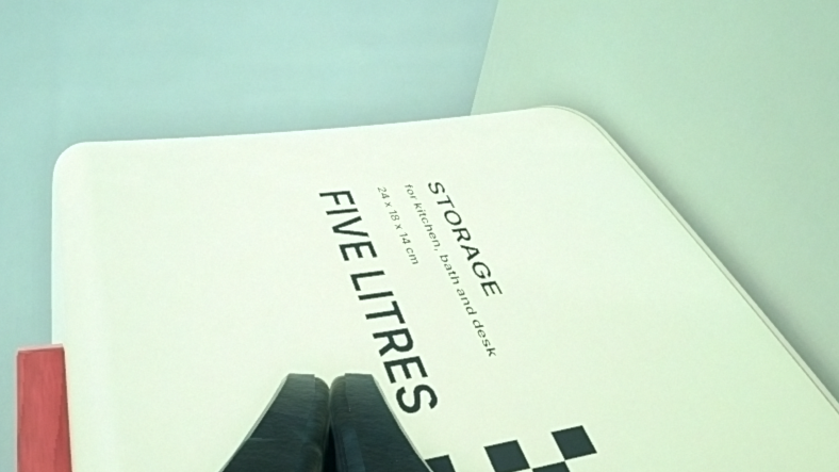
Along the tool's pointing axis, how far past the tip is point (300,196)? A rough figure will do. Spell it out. eight centimetres
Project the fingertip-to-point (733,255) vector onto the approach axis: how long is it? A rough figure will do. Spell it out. seven centimetres
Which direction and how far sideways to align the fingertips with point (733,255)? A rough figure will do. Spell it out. right nine centimetres
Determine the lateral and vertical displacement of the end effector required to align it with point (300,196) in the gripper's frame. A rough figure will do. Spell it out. left one centimetre and up one centimetre
